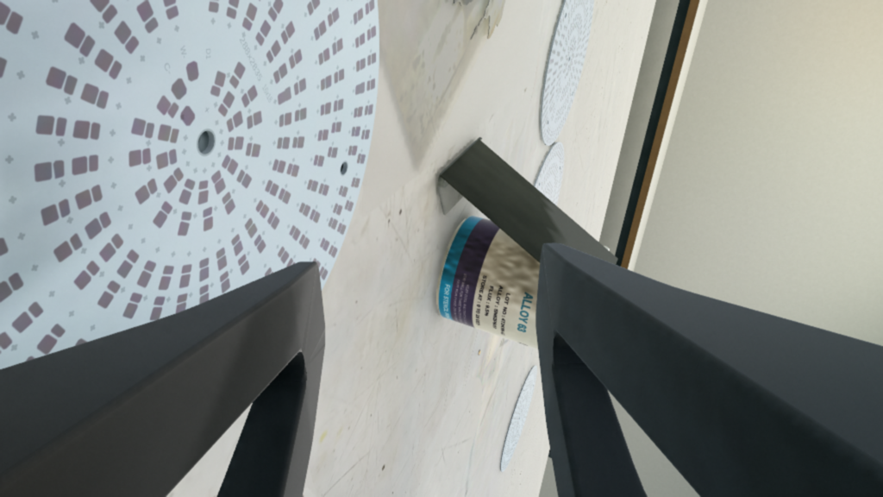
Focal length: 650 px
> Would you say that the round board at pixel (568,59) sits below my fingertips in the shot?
No.
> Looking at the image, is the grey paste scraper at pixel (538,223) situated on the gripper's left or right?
Right.
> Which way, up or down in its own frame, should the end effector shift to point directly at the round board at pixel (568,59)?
Down.
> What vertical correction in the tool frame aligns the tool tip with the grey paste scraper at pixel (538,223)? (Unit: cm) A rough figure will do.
Down 8 cm.
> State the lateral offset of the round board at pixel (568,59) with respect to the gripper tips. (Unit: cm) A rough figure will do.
Right 9 cm.
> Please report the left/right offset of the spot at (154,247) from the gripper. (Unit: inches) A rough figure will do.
Left 2 in.
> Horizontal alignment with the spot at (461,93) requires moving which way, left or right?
Right.
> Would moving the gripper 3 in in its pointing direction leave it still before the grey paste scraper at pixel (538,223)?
Yes.
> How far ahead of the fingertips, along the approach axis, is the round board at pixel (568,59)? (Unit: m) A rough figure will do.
0.40 m.
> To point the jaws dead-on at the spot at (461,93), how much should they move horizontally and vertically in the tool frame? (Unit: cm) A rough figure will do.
Right 1 cm / down 3 cm.
